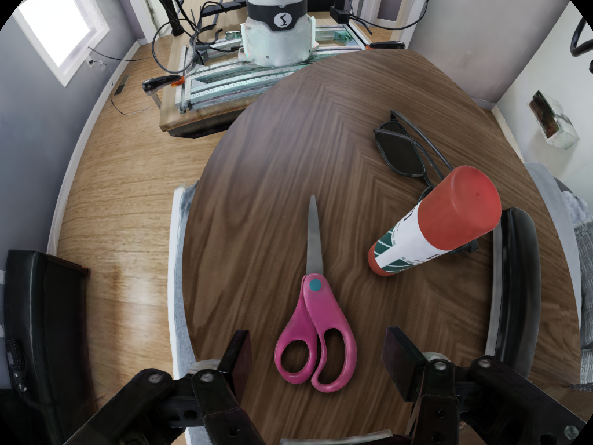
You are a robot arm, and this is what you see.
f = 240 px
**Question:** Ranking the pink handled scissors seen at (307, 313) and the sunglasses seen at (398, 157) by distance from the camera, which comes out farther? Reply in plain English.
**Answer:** The sunglasses, by depth.

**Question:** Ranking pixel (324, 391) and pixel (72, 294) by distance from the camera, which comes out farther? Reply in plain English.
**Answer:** Pixel (72, 294), by depth.

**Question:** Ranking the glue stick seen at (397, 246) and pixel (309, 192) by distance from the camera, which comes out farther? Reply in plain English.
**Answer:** Pixel (309, 192), by depth.

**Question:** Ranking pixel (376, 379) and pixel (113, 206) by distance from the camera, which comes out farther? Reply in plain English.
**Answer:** Pixel (113, 206), by depth.

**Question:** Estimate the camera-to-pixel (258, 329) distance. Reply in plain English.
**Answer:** Somewhere near 15.0 cm.

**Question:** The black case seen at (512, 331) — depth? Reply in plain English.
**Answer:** Looks like 11.5 cm.

